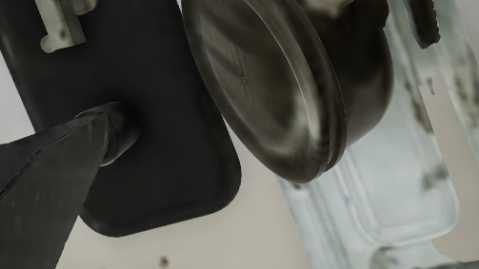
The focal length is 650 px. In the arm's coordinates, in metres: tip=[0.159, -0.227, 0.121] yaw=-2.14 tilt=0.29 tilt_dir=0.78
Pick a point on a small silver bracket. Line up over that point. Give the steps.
Small silver bracket: at (51, 8)
Going straight down, the gripper lands at: (363, 77)
Offset right in the picture ≈ -0.120 m
Offset up in the picture ≈ 0.004 m
Picture right, in the arm's axes = (cos(yaw), sin(yaw)) = (cos(-2.14), sin(-2.14)) = (-0.539, -0.842)
Picture up, in the arm's axes = (-sin(yaw), cos(yaw)) = (0.842, -0.539)
Move = offset right × picture right + offset up × picture up = -0.120 × (-0.539, -0.842) + 0.004 × (0.842, -0.539) = (0.068, 0.099) m
New position = tip + move = (0.159, -0.227) + (0.068, 0.099) = (0.227, -0.128) m
Distance to move = √(0.068² + 0.099²) = 0.120 m
Lined up to begin with (within 0.02 m)? 0.120 ≥ 0.02, so no
